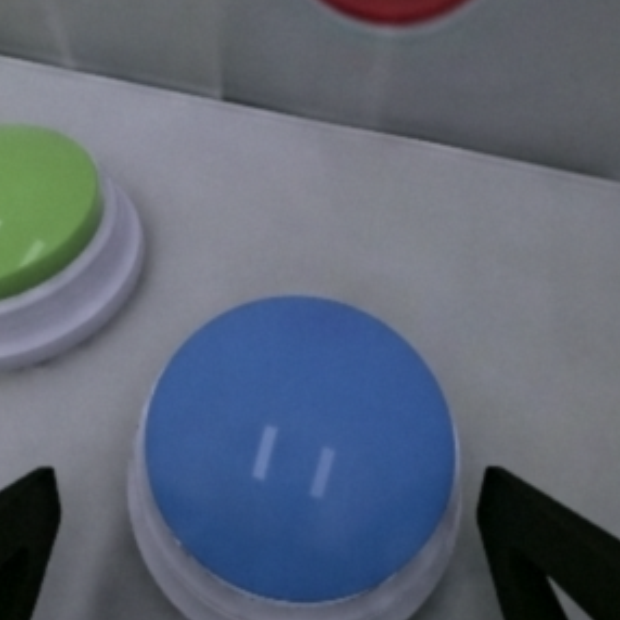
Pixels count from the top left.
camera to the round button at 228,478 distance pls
4 in
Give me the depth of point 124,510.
5 in
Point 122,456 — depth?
6 in
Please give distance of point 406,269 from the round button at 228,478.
4 in
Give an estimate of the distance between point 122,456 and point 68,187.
3 in
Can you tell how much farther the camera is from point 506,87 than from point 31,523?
5 in
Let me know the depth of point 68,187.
6 in
